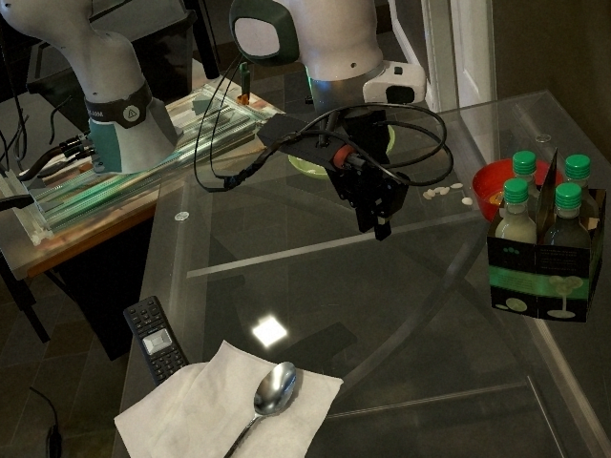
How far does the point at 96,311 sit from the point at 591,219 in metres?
1.481

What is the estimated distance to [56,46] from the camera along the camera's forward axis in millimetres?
1157

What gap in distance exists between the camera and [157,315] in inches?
36.72

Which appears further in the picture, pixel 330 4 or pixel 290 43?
pixel 290 43

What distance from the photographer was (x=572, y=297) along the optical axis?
31.38 inches

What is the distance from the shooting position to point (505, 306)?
2.784ft

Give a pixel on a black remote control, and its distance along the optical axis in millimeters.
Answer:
[160,361], 863 millimeters

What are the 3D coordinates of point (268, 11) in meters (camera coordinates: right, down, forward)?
(-0.040, -0.235, 0.758)

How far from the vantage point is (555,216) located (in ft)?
2.643

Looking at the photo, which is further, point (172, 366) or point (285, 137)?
point (172, 366)

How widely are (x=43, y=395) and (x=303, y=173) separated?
1.225 m

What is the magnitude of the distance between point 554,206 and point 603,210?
0.056m

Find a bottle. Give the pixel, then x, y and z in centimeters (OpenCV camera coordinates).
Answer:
(577, 234), at (29.1, 0.6, 76.3)

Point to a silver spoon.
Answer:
(271, 393)

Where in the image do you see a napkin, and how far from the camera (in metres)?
[147, 422], 0.803 metres

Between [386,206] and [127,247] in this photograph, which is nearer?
[386,206]

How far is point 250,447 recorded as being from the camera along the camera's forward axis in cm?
75.7

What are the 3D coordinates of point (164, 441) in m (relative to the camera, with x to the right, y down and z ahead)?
(-0.156, 0.236, 0.775)

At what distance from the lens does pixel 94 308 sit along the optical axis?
1.954 m

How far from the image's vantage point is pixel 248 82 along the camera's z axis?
4.659 ft

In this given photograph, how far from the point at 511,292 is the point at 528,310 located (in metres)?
0.030
